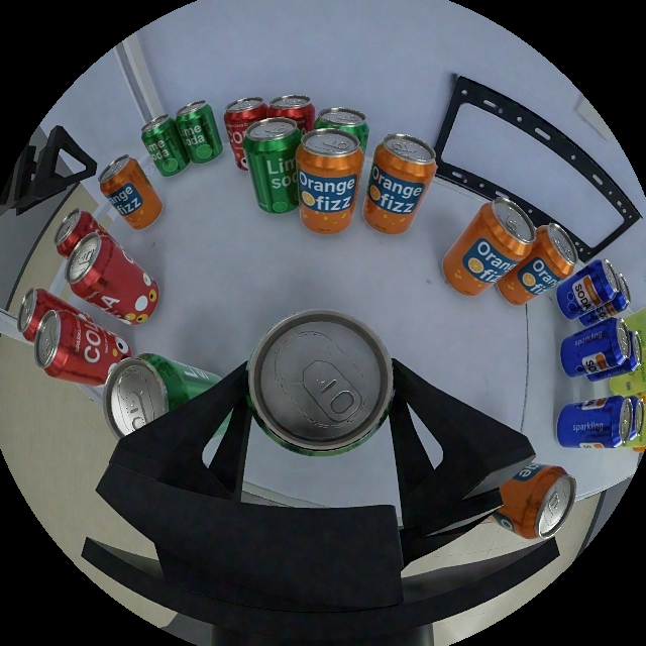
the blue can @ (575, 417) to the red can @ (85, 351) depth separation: 0.025 m
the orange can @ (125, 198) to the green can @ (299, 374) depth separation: 0.123 m
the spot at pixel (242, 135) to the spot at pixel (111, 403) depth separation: 0.142 m
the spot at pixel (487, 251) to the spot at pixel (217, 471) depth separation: 0.096 m
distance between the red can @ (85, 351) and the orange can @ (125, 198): 0.212 m
